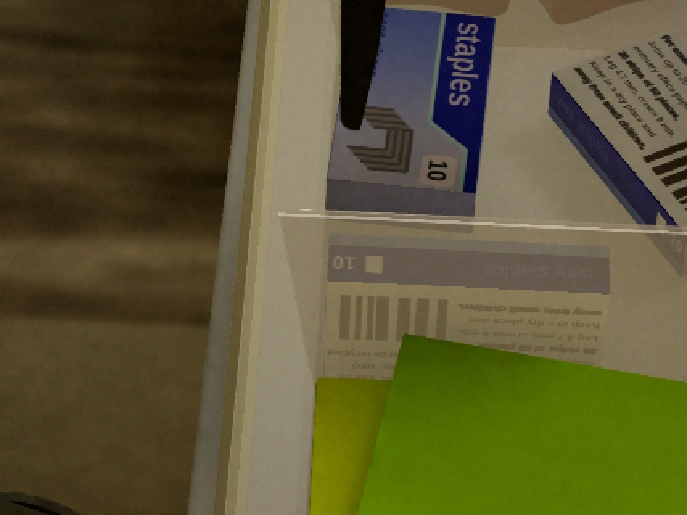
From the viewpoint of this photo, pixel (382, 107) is 0.5 meters away.
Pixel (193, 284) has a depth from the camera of 1.5 meters.
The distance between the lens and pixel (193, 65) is 1.6 meters.
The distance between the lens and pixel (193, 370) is 1.4 meters.
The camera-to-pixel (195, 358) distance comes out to 1.4 meters.
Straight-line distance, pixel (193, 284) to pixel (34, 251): 0.1 meters.
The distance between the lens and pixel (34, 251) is 1.5 meters.
